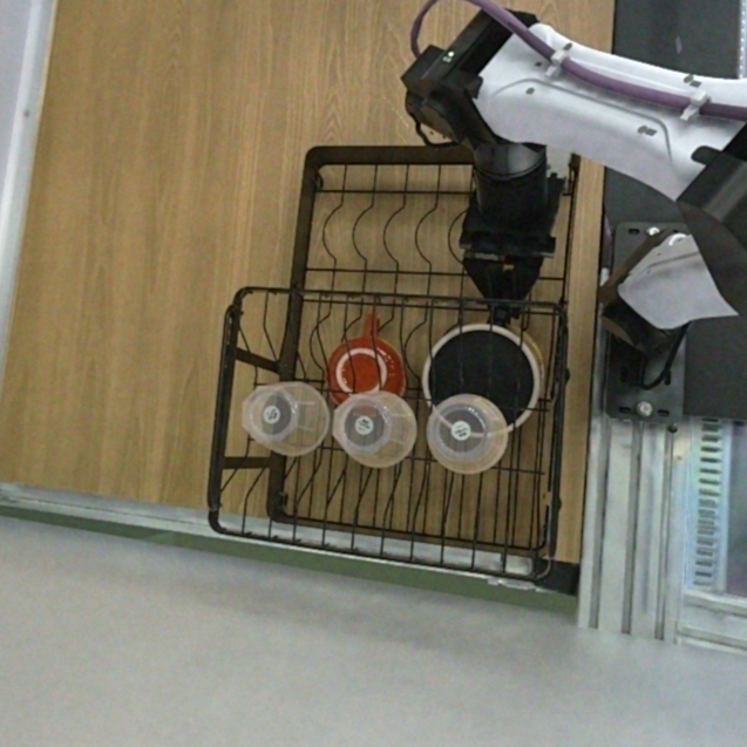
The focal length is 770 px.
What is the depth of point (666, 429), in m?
0.78
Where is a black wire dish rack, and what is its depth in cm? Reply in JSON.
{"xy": [398, 156], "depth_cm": 83.9}
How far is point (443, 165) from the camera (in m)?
0.87
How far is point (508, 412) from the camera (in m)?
0.68
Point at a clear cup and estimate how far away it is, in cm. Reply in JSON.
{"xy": [470, 422], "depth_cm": 56.6}
